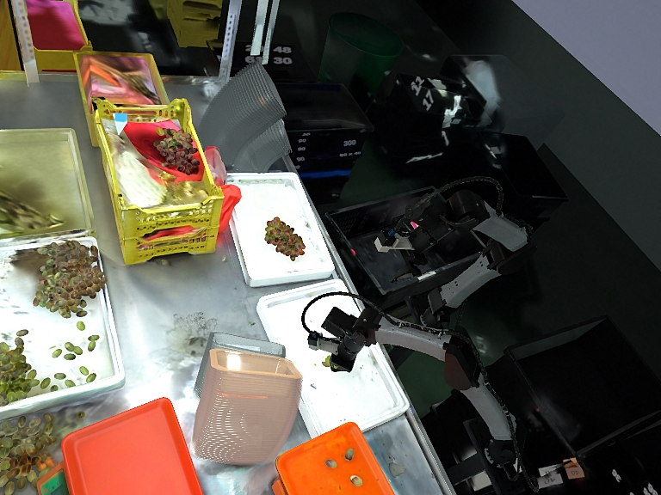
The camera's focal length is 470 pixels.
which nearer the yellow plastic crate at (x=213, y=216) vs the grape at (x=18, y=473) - the grape
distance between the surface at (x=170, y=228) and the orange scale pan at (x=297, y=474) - 0.75 m
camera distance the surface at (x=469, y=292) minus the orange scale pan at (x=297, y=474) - 0.26 m
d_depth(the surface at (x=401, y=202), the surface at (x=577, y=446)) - 0.32 m
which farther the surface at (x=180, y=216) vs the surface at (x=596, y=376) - the surface at (x=596, y=376)
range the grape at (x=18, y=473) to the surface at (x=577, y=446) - 1.74 m
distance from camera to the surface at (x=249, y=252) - 1.57 m
